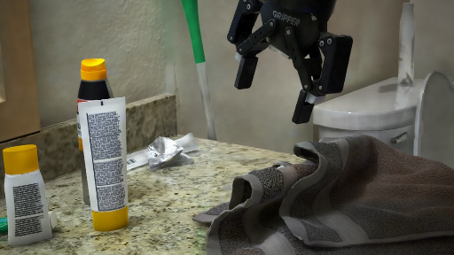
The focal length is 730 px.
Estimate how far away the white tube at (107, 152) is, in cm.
89.4
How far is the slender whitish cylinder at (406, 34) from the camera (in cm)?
187.8
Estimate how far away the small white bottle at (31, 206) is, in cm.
84.2
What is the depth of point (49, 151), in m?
1.073
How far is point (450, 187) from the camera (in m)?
0.942
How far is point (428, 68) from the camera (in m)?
2.188
